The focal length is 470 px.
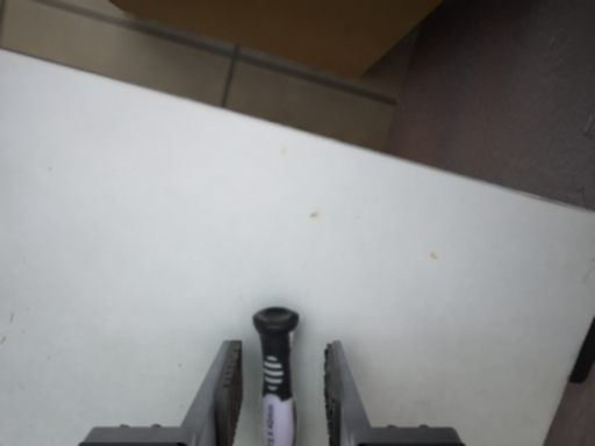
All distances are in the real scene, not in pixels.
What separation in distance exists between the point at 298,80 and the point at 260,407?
0.780 meters

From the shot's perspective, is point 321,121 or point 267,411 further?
point 321,121

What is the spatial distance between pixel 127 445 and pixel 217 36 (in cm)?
84.1

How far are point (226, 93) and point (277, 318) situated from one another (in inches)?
30.61

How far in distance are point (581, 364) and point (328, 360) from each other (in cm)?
12.7

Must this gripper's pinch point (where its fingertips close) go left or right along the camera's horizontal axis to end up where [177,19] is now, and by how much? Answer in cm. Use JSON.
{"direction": "left", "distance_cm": 19.5}

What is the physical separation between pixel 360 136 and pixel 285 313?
0.762m

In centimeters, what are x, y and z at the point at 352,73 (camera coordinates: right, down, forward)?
(9.8, -26.5, 83.1)

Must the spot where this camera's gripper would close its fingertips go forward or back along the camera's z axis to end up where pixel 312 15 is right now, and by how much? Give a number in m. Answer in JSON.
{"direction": "forward", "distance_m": 0.333}

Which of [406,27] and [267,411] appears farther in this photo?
[406,27]

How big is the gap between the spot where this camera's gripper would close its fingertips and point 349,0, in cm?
35.9

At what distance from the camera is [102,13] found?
86.3 cm

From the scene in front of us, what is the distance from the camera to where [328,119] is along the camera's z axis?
2.952 feet

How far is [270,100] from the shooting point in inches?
35.16

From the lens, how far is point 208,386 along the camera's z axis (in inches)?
5.77

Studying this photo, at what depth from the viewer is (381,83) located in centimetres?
88.7

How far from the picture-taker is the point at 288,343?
17.9 cm

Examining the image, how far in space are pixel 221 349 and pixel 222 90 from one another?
785mm

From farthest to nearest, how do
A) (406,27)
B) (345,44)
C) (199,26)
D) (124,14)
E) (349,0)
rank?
(124,14), (199,26), (345,44), (406,27), (349,0)

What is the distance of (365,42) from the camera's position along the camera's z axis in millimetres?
568

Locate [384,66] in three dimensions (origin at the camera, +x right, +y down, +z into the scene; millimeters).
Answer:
(163, -294, 882)

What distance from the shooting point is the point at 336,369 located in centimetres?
15.8

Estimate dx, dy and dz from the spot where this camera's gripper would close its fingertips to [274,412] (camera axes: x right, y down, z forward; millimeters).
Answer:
(-3, 17, 1)

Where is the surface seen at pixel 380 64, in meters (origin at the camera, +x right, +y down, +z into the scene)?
(0.156, -0.298, 0.881)

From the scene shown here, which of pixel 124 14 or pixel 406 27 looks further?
pixel 124 14

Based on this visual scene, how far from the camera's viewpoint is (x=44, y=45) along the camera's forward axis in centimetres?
87.4

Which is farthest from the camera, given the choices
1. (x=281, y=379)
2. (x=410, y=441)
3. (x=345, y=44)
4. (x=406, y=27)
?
(x=345, y=44)
